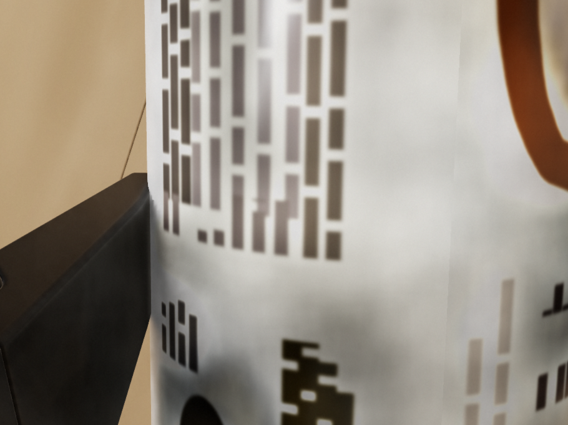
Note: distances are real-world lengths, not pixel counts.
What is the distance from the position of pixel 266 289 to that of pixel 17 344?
0.094ft

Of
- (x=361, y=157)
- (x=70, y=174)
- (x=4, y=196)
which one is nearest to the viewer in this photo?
(x=361, y=157)

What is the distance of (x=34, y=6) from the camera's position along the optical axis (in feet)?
0.662

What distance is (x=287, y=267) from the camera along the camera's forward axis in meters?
0.081

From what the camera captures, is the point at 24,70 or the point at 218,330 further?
the point at 24,70

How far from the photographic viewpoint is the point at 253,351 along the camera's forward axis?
8.5 cm

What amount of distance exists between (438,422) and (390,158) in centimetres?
3.0

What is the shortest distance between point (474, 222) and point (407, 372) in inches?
0.71

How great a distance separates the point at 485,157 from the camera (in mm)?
78

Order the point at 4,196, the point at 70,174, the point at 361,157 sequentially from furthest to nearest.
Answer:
1. the point at 4,196
2. the point at 70,174
3. the point at 361,157

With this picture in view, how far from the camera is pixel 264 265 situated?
3.23 inches

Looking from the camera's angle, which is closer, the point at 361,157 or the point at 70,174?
the point at 361,157

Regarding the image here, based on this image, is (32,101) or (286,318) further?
(32,101)

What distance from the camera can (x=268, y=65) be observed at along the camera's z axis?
0.256ft

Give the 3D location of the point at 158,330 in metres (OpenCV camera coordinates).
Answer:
(-0.017, 0.016, 0.099)

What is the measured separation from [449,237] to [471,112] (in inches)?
0.53

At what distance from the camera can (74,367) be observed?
77mm

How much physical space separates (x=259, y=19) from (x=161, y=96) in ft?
0.064

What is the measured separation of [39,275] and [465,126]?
46 mm

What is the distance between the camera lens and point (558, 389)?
89mm

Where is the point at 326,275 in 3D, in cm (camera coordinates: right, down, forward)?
(0.5, 0.7, 8.0)

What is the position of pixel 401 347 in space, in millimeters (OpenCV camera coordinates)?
(13, 15, 80)

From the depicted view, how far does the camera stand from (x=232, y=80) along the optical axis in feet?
0.265
